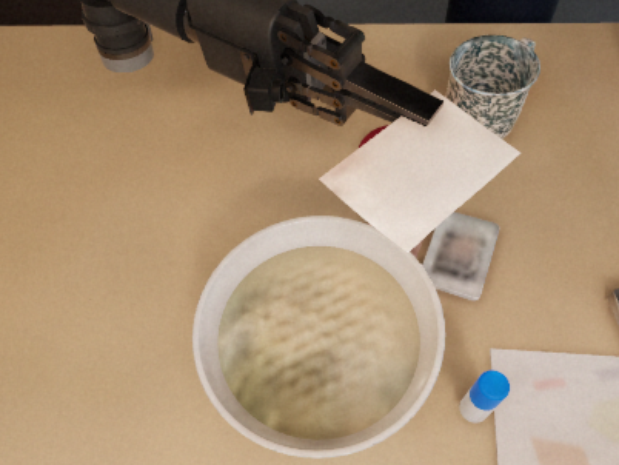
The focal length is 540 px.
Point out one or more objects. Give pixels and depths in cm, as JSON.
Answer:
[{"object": "white bowl", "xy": [341, 337], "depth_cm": 45.0}, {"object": "card", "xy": [422, 160], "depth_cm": 36.6}]

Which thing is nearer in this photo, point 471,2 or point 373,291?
point 373,291

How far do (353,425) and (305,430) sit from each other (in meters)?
0.037

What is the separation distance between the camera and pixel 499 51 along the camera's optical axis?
62.1 centimetres

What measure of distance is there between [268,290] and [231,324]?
4.4 centimetres

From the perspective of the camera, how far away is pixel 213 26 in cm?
42.3

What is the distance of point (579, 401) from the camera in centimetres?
48.5

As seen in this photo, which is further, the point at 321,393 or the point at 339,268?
the point at 339,268

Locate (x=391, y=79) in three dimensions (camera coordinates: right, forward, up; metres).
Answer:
(0.058, 0.391, 0.107)

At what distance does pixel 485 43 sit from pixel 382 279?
0.312 metres

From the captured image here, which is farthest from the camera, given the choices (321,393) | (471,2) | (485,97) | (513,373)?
(471,2)

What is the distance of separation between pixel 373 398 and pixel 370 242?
0.446ft

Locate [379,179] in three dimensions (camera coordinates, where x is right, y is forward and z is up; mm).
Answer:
(46, 362, 35)

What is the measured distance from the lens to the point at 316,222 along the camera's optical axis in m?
0.488

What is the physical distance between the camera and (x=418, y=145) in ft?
1.221

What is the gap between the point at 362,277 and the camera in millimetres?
479

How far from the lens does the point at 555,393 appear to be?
490mm

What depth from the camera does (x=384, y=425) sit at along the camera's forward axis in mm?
402
